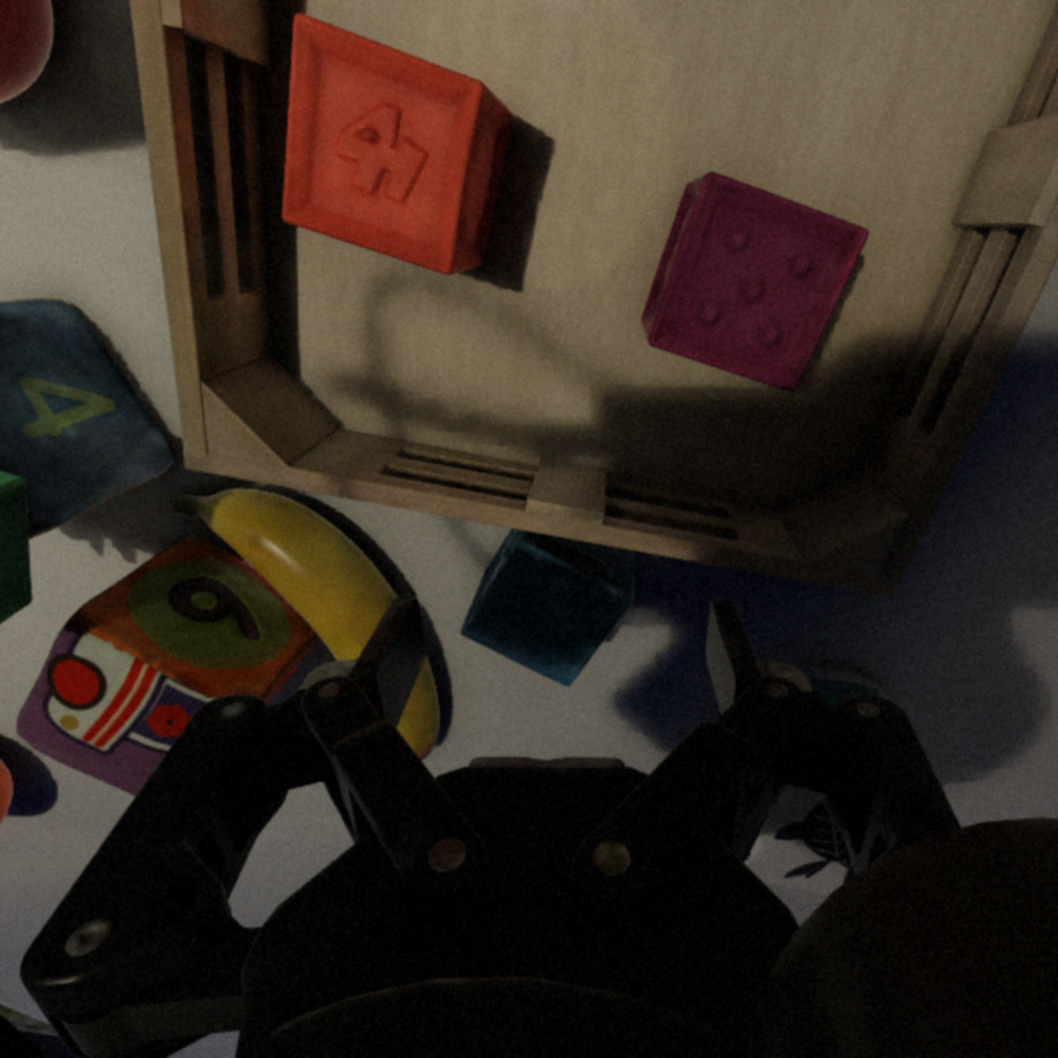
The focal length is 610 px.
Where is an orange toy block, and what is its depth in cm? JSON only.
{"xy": [381, 144], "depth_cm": 17.8}
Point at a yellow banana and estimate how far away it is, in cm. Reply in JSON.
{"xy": [283, 526], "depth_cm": 26.5}
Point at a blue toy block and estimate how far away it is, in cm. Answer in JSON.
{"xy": [551, 614], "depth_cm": 25.5}
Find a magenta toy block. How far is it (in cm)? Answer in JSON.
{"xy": [751, 260], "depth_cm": 19.2}
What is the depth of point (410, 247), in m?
0.190
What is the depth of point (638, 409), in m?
0.264
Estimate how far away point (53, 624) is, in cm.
32.5
